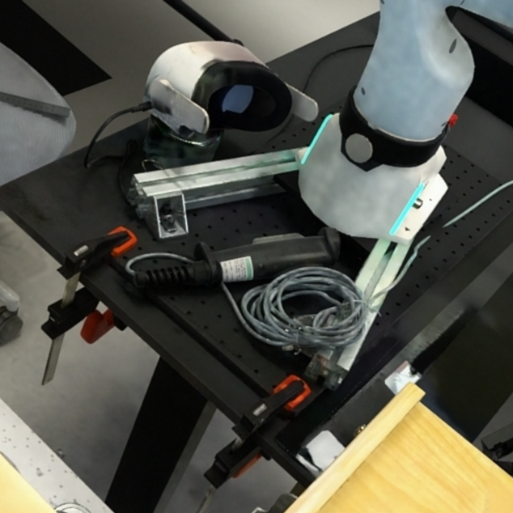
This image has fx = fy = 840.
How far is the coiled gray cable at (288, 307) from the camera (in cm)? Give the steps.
Real span ≈ 13.8 cm
Edges: (241, 307), (366, 307)
Apparent span = 366 - 241 = 125 px
Depth = focal length * real span / apparent span = 840 * 13.8 / 125 = 92.7 cm
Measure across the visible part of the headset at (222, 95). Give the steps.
Real span ≈ 11.2 cm
Edges: (218, 41), (226, 129)
Apparent span = sqrt((226 - 218)^2 + (129 - 41)^2) = 88 px
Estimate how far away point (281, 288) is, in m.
0.946
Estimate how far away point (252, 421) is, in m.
0.817
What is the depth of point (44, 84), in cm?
154.6
